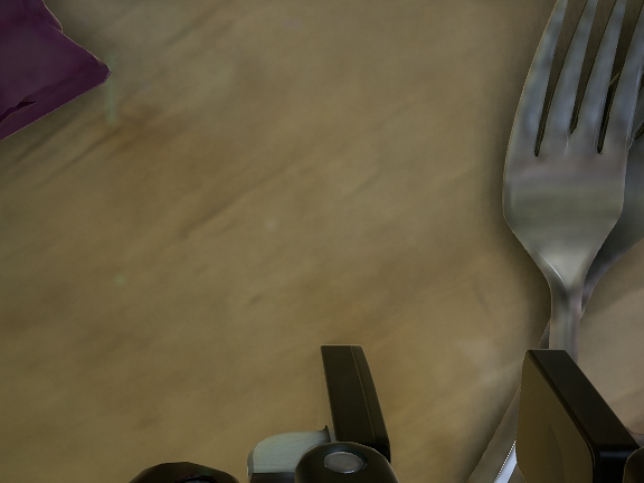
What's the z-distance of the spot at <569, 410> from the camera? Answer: 0.145 m
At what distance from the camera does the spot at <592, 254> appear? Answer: 0.221 m
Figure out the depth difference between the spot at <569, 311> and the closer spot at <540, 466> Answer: 0.061 m
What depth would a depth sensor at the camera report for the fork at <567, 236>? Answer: 0.221 m
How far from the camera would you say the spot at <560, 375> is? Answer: 0.157 m
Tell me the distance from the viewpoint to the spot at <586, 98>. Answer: 0.207 m
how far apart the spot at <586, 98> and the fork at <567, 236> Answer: 0.031 m
